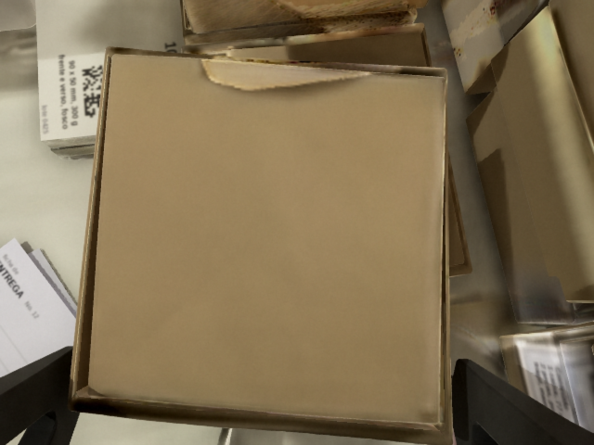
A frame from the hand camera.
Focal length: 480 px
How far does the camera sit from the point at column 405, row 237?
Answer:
Approximately 0.102 meters
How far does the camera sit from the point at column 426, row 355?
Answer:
Approximately 0.098 meters
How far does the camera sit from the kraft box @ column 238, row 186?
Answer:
Approximately 0.103 meters
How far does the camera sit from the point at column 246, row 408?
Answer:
Approximately 0.096 meters
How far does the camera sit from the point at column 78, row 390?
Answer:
Approximately 0.099 meters
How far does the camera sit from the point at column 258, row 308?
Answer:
Approximately 0.099 meters
